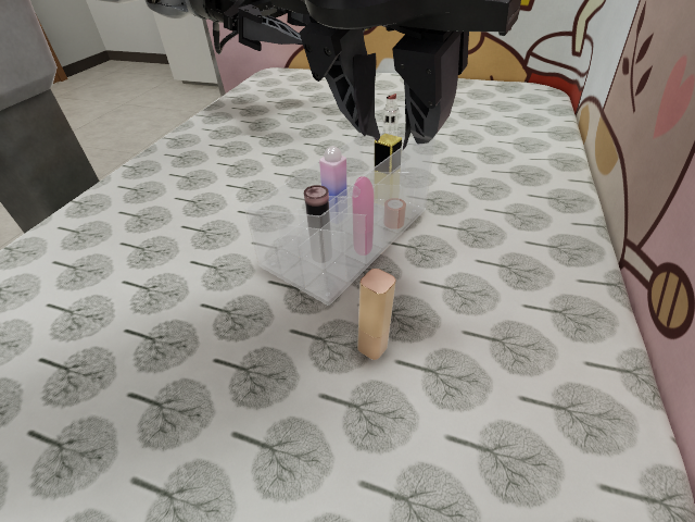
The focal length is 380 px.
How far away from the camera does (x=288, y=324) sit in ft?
1.048

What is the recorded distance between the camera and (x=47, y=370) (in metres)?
0.294

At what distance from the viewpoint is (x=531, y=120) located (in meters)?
0.600

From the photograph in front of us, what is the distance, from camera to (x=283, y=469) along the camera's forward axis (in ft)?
0.779

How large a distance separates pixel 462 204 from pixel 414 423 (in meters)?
0.265

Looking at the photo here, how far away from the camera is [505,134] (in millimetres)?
567

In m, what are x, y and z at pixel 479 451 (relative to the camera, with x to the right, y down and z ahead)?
(0.083, 0.120, 0.242)

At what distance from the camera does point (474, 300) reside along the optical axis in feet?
1.092

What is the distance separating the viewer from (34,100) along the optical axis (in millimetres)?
499

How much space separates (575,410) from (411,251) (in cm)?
18.8

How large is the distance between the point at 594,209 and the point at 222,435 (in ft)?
1.396

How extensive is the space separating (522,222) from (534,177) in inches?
3.76

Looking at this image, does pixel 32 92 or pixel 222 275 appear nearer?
pixel 222 275

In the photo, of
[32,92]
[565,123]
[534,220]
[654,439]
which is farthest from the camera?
[565,123]

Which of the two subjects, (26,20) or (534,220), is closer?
(534,220)

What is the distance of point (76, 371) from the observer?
292 mm

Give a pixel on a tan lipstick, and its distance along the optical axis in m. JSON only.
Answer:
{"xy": [374, 345], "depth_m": 0.277}

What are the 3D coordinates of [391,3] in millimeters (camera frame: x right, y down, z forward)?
(20, -119, 178)
